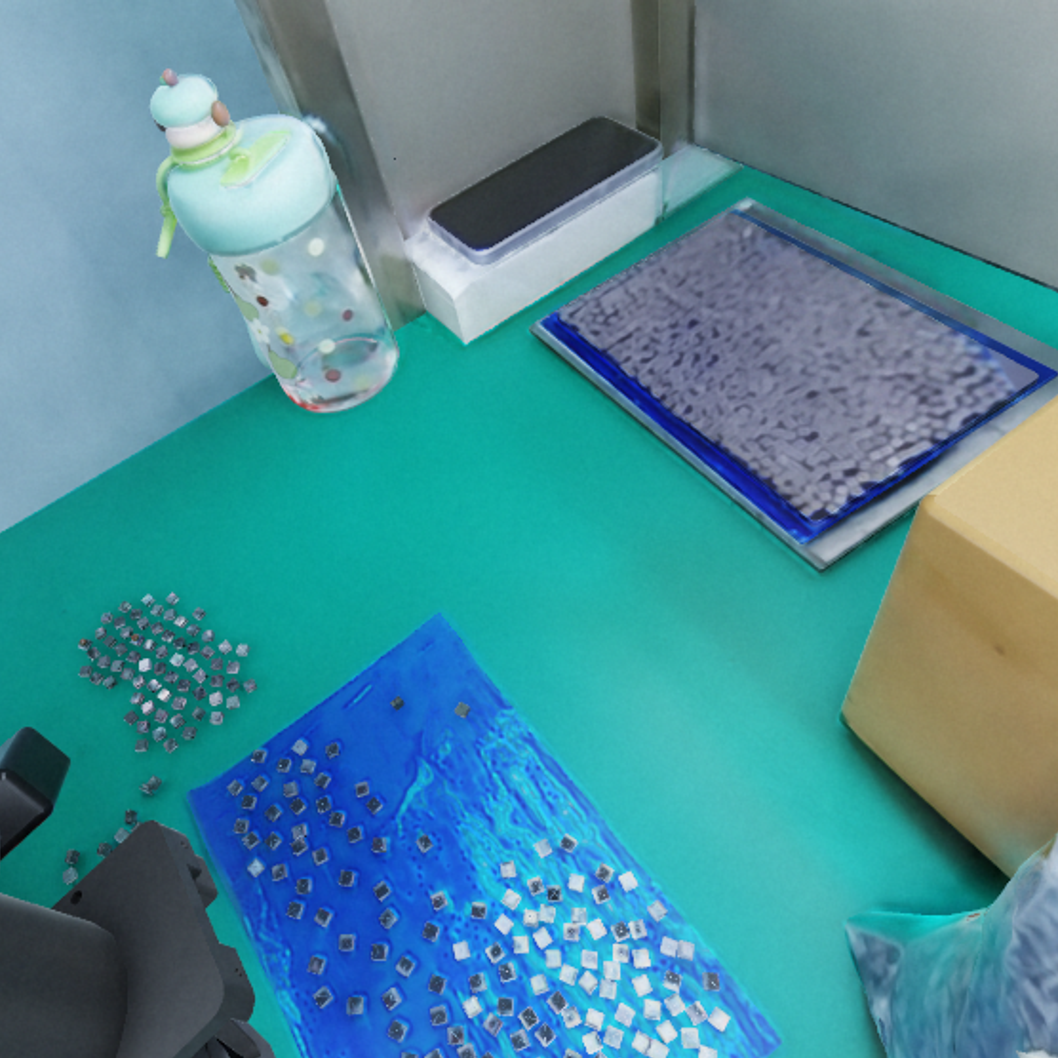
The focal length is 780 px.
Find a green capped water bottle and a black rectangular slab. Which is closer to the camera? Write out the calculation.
Green capped water bottle: pixel (332, 309), depth ≈ 46.6 cm
Black rectangular slab: pixel (611, 158), depth ≈ 52.9 cm
Compare the depths: 46.6 < 52.9
Closer: green capped water bottle
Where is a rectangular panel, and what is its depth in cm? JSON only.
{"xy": [881, 398], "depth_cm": 41.0}
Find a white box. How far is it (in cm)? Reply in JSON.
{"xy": [472, 309], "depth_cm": 52.0}
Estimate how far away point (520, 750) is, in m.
0.357
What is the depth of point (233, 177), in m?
0.397
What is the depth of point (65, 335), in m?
0.816
